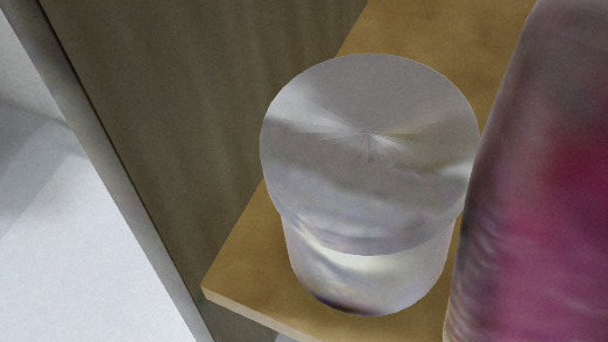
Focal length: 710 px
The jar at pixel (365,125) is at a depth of 23 cm.
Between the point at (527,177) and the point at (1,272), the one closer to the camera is the point at (527,177).
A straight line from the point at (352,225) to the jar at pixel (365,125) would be 4 cm long.
